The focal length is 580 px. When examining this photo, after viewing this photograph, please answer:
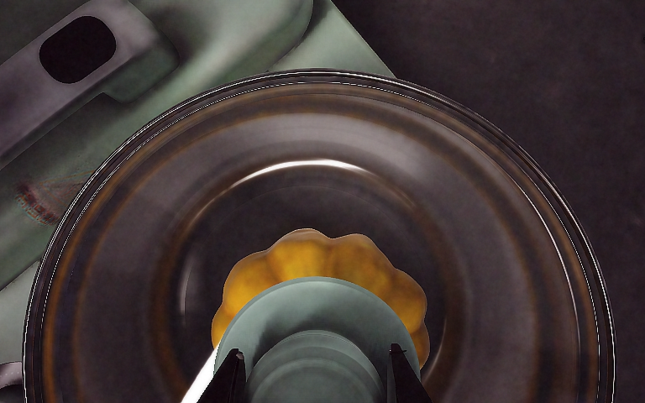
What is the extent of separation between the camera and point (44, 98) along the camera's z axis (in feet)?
0.584

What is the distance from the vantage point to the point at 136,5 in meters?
0.217

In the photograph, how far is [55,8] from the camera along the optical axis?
0.709 feet

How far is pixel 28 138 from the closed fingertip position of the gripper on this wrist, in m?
0.117

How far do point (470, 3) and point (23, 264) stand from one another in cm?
25.2

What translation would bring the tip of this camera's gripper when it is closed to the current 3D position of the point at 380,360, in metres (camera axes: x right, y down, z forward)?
(0.015, 0.001, 0.007)

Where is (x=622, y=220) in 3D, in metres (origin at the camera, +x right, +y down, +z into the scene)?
(0.160, 0.010, 0.312)

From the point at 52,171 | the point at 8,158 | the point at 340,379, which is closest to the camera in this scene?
the point at 340,379

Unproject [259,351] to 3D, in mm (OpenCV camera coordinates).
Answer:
(-15, 35, 136)

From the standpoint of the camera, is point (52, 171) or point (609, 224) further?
point (609, 224)

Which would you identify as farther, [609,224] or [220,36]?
[609,224]

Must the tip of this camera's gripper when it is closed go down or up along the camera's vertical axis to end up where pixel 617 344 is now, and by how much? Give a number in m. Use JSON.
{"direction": "down", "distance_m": 0.040}

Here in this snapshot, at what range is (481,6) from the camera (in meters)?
0.313

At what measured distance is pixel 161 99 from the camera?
0.217m

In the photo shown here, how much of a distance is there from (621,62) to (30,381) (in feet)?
1.022

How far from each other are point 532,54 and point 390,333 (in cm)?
22.9

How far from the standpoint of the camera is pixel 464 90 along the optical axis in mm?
311

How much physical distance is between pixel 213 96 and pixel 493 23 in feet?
0.687

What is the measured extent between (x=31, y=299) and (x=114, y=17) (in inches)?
3.49

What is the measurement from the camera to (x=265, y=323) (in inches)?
5.39

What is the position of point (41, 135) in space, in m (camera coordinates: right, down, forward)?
(-0.089, -0.021, 0.184)

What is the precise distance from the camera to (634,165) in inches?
12.31

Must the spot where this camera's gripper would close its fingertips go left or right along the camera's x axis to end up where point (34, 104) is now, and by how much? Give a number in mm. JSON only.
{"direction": "left", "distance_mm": 86}

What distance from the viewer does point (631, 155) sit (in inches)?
12.32

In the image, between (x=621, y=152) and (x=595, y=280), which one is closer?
(x=595, y=280)

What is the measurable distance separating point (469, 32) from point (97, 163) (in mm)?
203

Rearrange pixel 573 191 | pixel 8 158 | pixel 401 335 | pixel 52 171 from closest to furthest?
pixel 401 335, pixel 8 158, pixel 52 171, pixel 573 191
